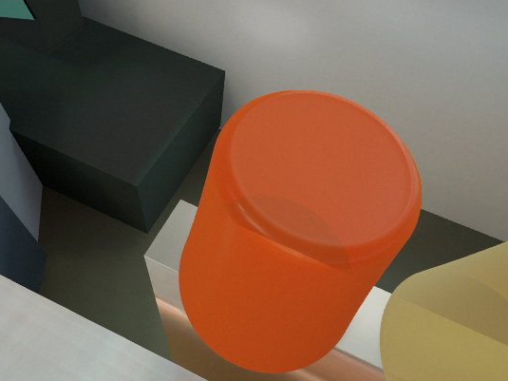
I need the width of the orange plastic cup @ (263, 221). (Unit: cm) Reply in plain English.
Just about 5.2cm.
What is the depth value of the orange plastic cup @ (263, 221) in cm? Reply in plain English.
Close to 8.2cm.
